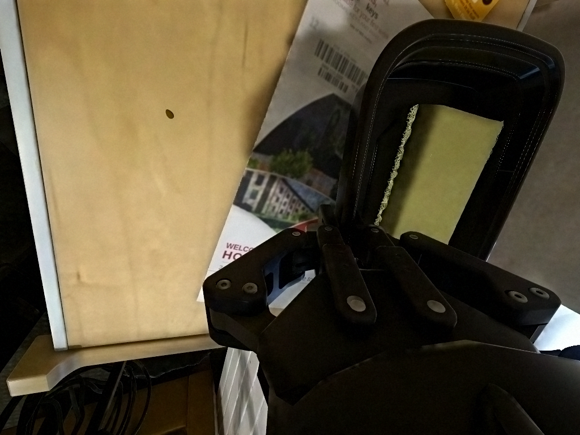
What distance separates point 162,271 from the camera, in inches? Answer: approx. 7.5 inches
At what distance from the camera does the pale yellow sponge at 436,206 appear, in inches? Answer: approx. 6.9 inches
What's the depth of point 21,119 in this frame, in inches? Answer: approx. 5.0 inches
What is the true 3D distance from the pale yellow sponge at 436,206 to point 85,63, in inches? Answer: approx. 9.3 inches
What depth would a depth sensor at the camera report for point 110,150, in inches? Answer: approx. 5.7 inches
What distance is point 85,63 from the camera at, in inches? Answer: approx. 5.0 inches
